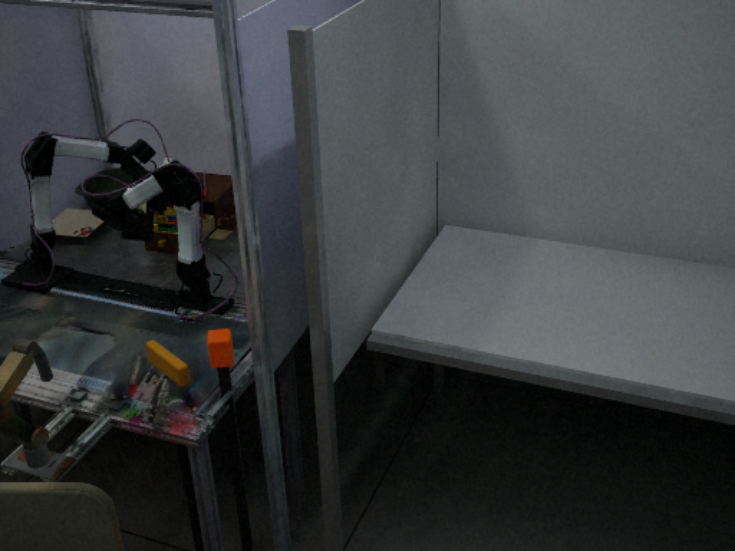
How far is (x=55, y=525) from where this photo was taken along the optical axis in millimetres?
1946

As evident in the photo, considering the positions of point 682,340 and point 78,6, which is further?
point 682,340

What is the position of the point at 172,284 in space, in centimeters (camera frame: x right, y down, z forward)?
(-62.9, 3.0, 283.6)

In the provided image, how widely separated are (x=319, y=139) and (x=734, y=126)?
1322 mm

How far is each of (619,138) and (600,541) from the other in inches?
51.09

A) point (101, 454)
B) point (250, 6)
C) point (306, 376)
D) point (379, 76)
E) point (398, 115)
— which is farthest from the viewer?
point (306, 376)

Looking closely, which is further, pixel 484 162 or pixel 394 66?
pixel 484 162

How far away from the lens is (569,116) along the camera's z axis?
2.792 metres

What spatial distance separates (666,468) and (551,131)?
4.203ft

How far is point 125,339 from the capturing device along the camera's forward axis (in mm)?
2567

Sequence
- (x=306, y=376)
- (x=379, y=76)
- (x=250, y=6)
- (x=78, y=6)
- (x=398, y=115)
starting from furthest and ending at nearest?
(x=306, y=376)
(x=250, y=6)
(x=398, y=115)
(x=379, y=76)
(x=78, y=6)

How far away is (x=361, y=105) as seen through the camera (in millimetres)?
2305

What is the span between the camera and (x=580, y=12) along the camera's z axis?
262.6 centimetres

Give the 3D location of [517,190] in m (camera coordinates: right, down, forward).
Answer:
(0.509, -0.290, 2.980)

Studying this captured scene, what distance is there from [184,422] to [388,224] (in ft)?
2.844

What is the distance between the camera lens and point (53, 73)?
127.66 inches

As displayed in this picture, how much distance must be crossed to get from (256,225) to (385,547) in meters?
1.258

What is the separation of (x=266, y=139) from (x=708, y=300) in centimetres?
142.4

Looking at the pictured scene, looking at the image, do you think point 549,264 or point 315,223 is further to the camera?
point 549,264

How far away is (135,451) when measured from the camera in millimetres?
3290

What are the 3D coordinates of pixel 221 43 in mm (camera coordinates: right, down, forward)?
(-321, -510, 1931)

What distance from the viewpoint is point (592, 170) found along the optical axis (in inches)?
112.08

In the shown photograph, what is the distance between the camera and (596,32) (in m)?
2.636
